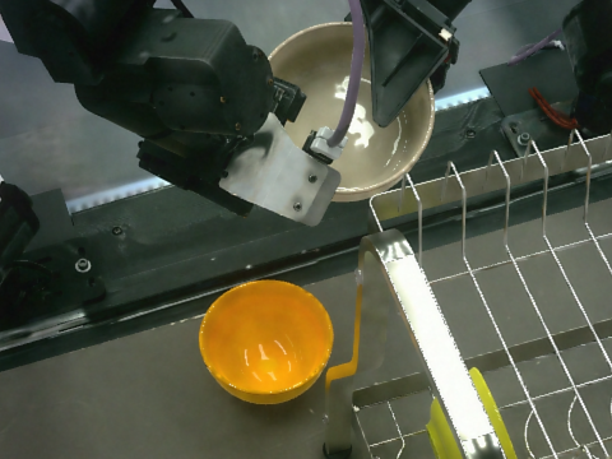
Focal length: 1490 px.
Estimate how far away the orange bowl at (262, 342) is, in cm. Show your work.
Physical size ~ 11.5 cm
Opposite edges: (220, 386), (312, 294)
Size in the image = sqrt((312 - 220)**2 + (386 - 294)**2) = 130 px
Distance from the camera = focal length * physical size / size in the image = 1490 * 11.5 / 130 = 131.8 cm
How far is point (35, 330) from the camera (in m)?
1.316
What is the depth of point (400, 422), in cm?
127.3
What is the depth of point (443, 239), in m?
1.402
